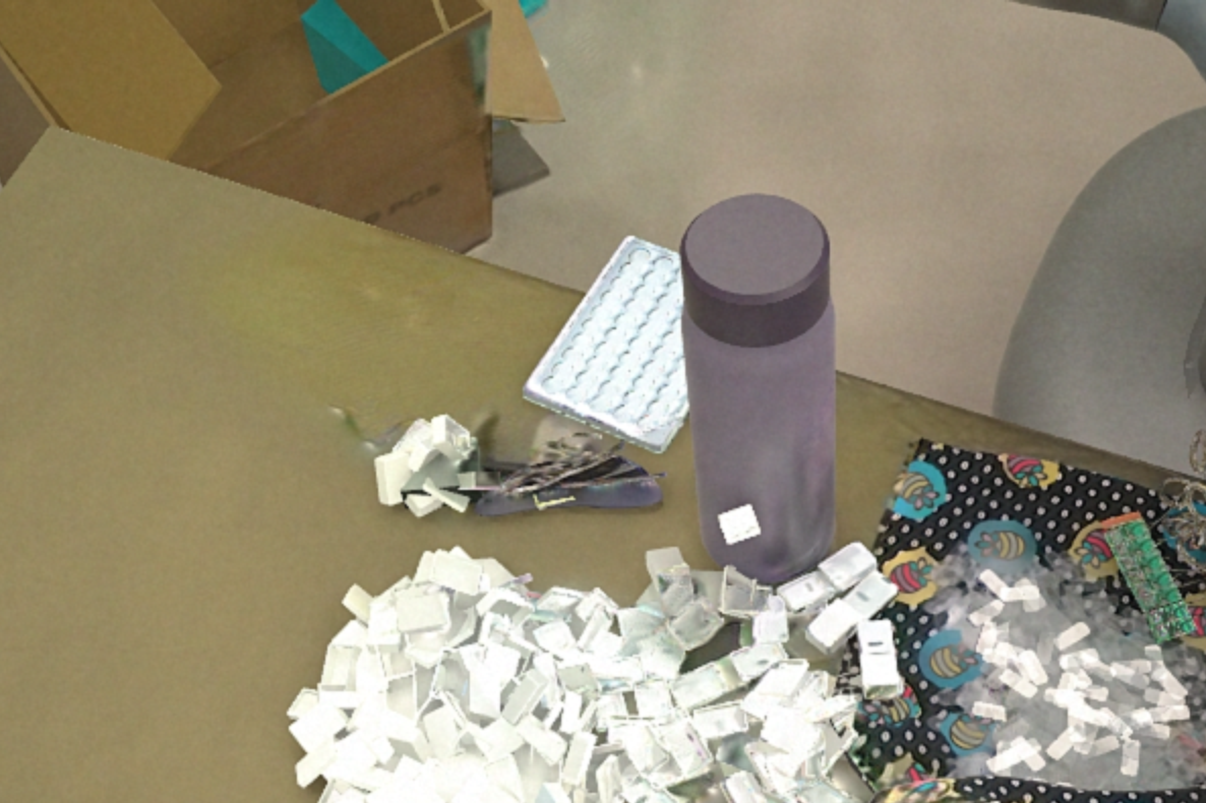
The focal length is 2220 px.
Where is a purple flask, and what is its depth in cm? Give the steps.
Position in the image: (773, 421)
Opposite edges: (691, 445), (835, 437)
Span in the image = √((835 - 691)² + (445 - 437)²) = 144 px
True span ≈ 7.2 cm
Distance from the camera = focal length × true span / span in the image = 2220 × 7.2 / 144 = 111.0 cm
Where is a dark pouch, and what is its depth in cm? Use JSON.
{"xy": [623, 476], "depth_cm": 123.9}
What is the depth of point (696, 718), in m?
1.152
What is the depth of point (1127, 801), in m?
1.061
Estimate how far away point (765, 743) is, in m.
1.124
